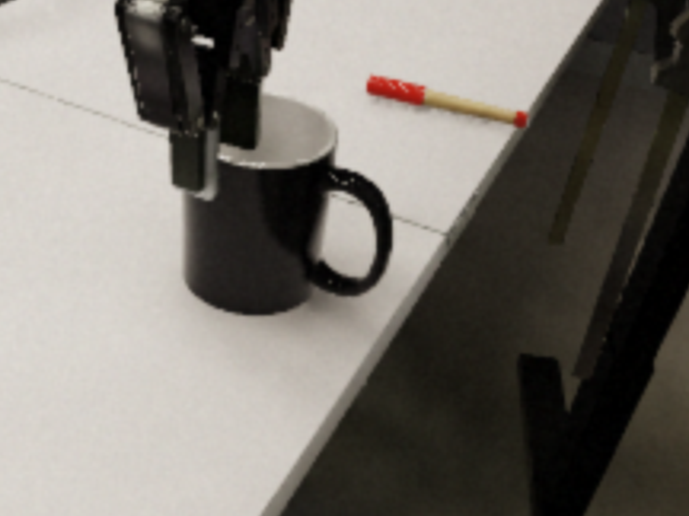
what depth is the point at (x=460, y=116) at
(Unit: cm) About 73.5 cm from the camera.
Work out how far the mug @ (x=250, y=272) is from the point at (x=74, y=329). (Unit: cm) About 9.8 cm.
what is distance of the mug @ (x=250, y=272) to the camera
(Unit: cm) That's 48.4 cm.
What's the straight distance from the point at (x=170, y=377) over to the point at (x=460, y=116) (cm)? About 37.6 cm.
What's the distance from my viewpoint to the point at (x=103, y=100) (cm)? I'd estimate 68.4 cm.
